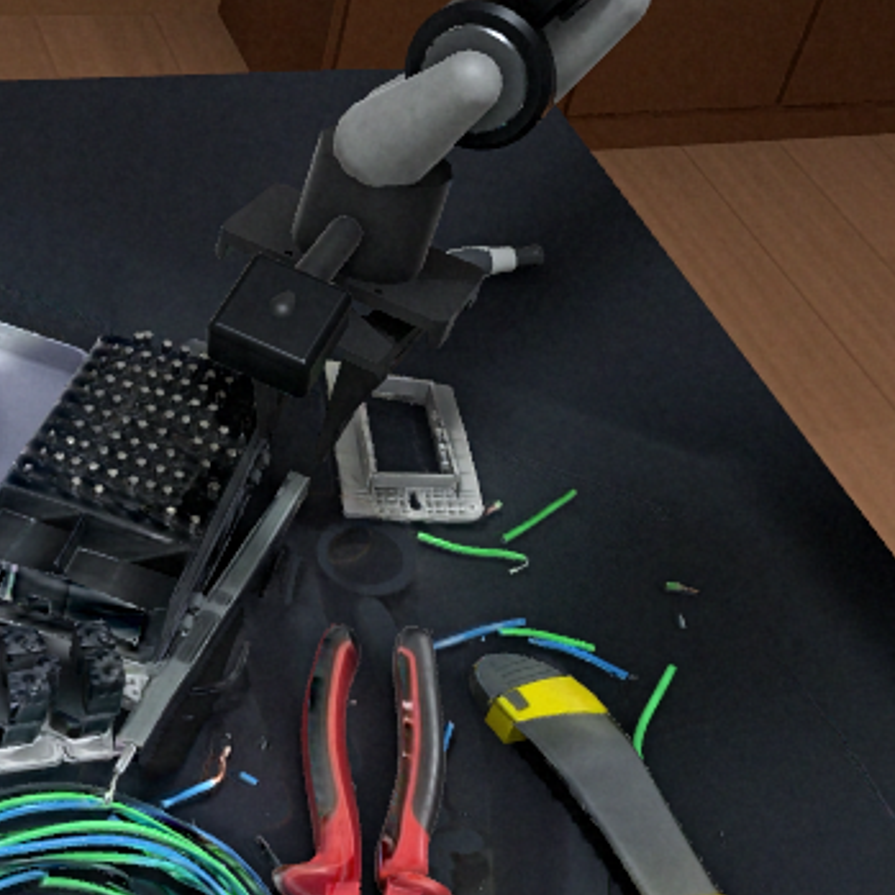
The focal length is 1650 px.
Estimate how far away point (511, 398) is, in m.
0.867
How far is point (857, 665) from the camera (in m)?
0.773
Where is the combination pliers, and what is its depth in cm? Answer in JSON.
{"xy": [332, 788], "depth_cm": 63.6}
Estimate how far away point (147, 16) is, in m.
2.615
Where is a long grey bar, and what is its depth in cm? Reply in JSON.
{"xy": [206, 619], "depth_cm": 69.7}
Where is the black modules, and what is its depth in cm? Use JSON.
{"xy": [47, 711], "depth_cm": 63.3}
